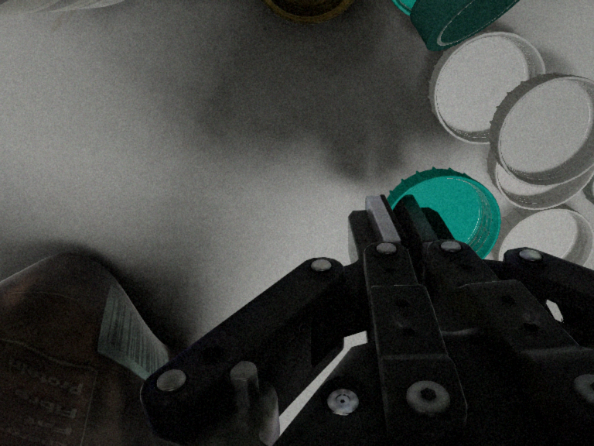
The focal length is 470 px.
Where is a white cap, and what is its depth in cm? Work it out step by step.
Position in the image: (559, 138)
Edge pixels: (540, 74), (540, 187)
Span in pixels = 187 - 74 = 113 px
True span ~ 4.0 cm
Distance from the camera = focal length * true span / span in pixels = 470 * 4.0 / 113 = 16.6 cm
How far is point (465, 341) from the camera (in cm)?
9.5
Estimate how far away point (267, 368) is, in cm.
10.0
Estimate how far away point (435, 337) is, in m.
0.086
